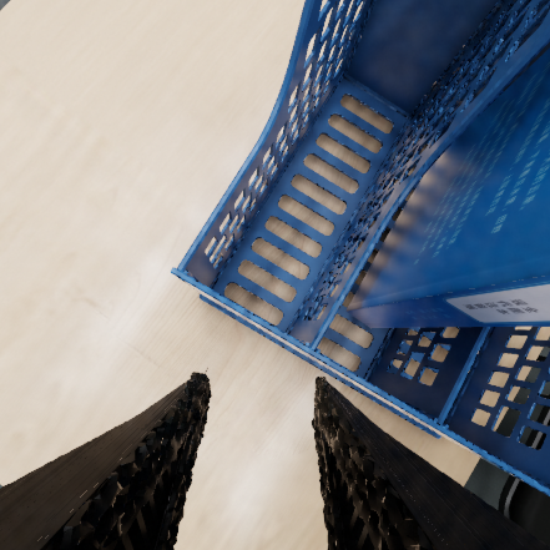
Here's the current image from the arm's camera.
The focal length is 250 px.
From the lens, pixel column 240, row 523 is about 0.179 m away.
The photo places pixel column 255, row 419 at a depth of 0.200 m.
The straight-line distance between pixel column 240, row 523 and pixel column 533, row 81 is 0.361 m.
